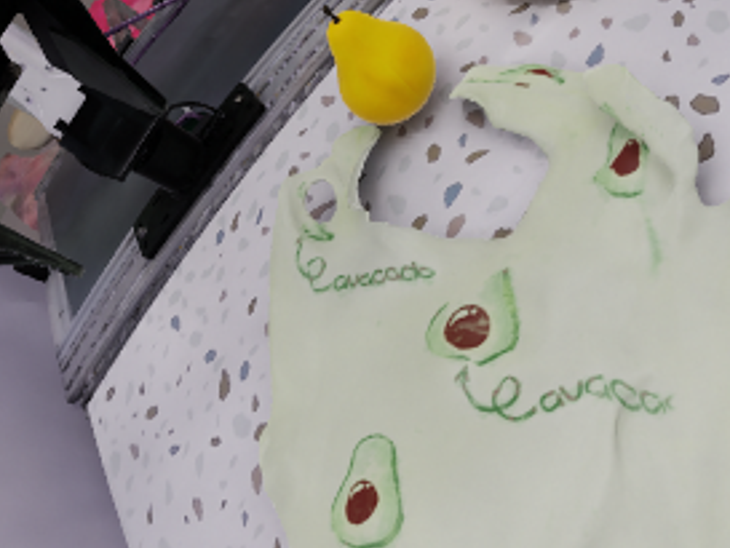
Question: Which object has the greater depth, the light green avocado-print sheet at <552, 429> or the yellow pear at <362, 44>?
Answer: the yellow pear

Question: Estimate the camera's range to the spot at pixel <696, 482>. [cm]
Answer: 26.0 cm

Question: Tell me the distance from the viewpoint to the spot at pixel <159, 81>. [cm]
Answer: 82.0 cm

